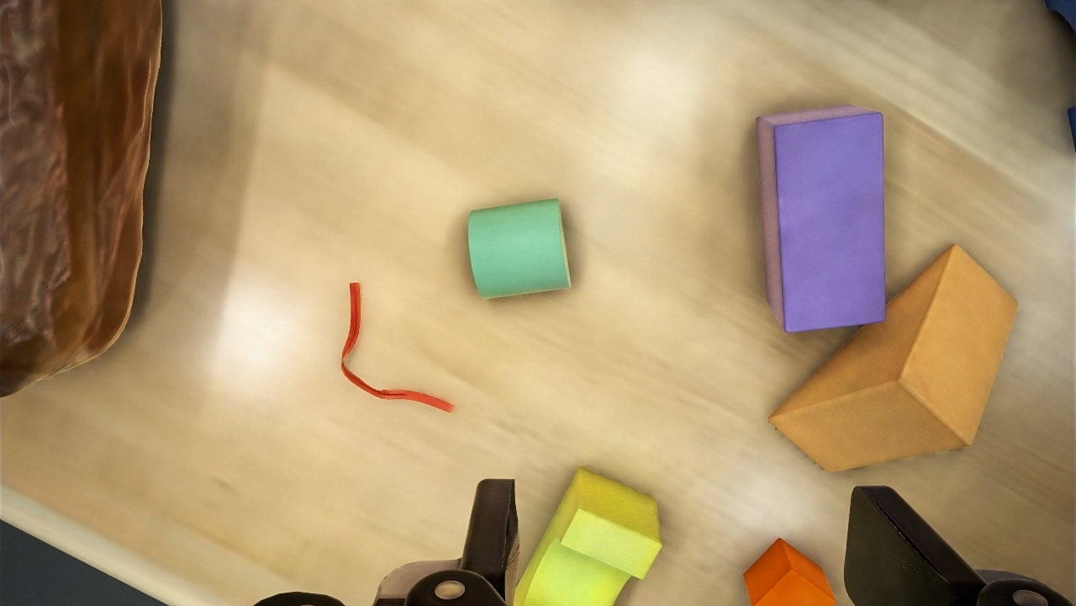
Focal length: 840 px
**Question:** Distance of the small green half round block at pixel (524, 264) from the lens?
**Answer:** About 32.6cm

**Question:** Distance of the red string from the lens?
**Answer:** About 35.1cm

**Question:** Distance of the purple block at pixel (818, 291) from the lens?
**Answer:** About 30.2cm

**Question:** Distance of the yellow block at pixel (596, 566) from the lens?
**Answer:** About 35.9cm

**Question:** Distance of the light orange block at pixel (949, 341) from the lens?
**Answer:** About 31.0cm

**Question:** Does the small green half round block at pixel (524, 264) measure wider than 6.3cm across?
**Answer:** No

